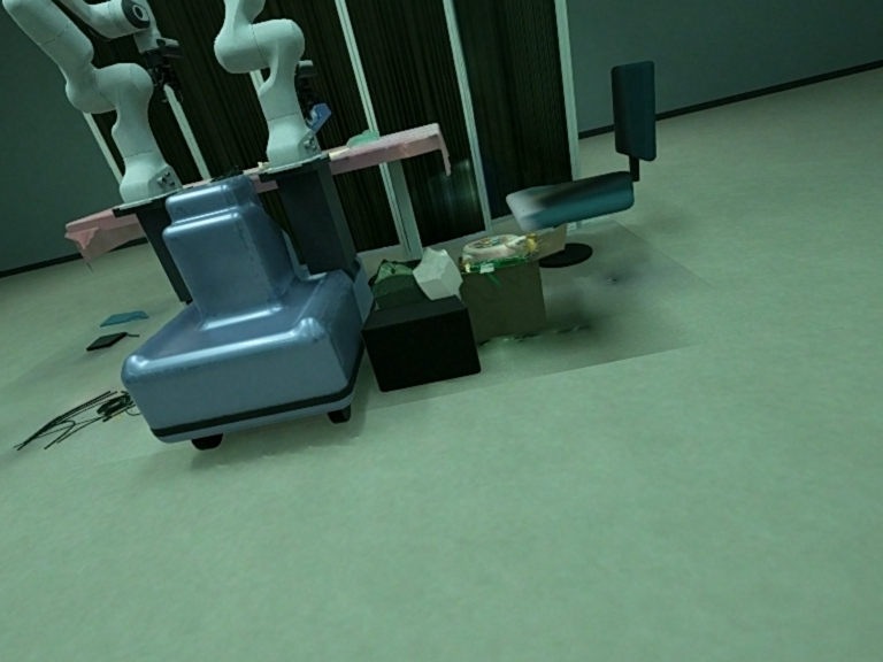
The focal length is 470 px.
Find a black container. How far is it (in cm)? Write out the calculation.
Pixel: (427, 313)
Edge pixels: (402, 262), (427, 383)
Size in pixels = sqrt((427 - 402)**2 + (383 - 262)**2) = 124 px
Physical size ~ 43.7 cm
Depth = focal length * physical size / size in pixels = 470 * 43.7 / 124 = 165.6 cm
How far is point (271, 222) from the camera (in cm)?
152.6
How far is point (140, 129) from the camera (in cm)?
148.5
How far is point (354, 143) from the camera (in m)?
2.19
